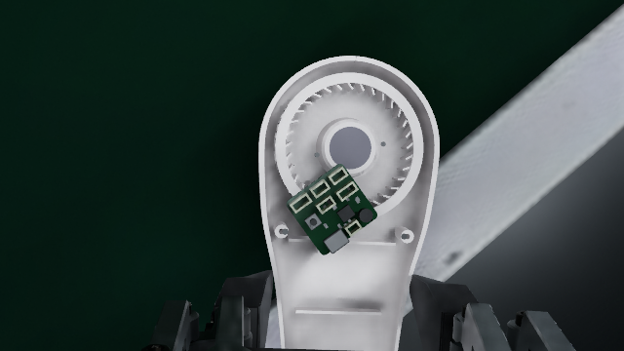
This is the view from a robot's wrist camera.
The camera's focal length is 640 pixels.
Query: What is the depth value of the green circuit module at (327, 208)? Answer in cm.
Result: 21.7
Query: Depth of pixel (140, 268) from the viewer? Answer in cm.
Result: 27.1
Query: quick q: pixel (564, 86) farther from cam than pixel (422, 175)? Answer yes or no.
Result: Yes
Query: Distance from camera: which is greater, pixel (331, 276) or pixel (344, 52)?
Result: pixel (344, 52)
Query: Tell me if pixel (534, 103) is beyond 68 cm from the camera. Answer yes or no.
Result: No
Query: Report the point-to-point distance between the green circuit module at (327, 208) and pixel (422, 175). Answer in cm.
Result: 4.1
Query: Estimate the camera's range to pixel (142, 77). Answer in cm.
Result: 27.4
